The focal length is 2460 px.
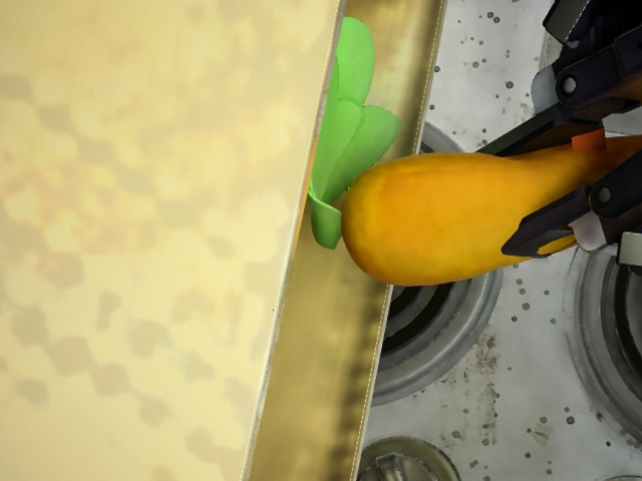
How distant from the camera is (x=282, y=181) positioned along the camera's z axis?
24.42 inches

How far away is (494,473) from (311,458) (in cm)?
25.3

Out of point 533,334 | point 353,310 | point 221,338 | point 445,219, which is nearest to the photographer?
point 221,338

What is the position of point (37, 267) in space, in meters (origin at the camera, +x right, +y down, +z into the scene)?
(-0.072, 0.007, 0.622)

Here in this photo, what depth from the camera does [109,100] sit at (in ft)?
2.07

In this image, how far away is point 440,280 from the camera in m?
0.73

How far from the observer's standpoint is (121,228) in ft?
2.04

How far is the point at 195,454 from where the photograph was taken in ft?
1.98

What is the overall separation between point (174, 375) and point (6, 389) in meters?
0.04

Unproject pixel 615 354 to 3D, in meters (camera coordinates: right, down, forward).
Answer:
(0.122, 0.047, 1.021)

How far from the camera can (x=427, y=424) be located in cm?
102.8

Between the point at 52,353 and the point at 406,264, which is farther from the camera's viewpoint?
the point at 406,264

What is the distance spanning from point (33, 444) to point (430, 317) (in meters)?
0.43

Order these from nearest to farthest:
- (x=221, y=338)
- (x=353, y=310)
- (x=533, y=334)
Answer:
1. (x=221, y=338)
2. (x=353, y=310)
3. (x=533, y=334)

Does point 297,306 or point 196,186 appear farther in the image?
point 297,306

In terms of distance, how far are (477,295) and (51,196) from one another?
0.43 meters

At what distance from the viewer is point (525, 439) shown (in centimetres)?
102.2

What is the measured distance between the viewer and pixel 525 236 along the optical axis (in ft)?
2.37

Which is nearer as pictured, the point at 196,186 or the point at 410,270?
the point at 196,186

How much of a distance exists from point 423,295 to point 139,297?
43.1 centimetres

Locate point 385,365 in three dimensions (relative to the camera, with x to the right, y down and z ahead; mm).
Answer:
(27, 52, 1032)

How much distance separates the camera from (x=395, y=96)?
810 millimetres
